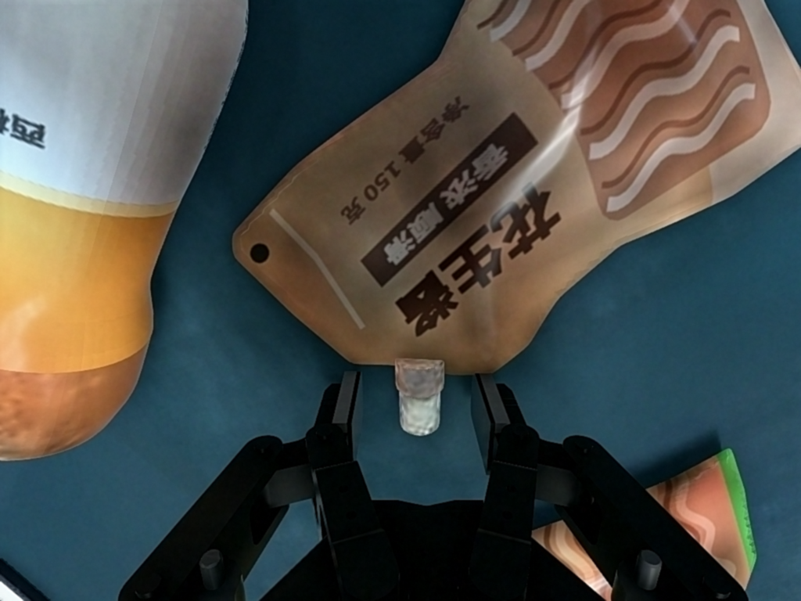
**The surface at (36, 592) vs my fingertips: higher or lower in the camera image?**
lower

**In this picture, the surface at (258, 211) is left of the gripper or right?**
left

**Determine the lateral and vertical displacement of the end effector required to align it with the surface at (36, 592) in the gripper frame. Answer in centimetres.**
20.2 cm left and 13.1 cm down

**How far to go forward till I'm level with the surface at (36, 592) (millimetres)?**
12 mm

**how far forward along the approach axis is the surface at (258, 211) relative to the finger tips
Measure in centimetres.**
0.6 cm

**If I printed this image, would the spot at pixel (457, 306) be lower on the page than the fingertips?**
no

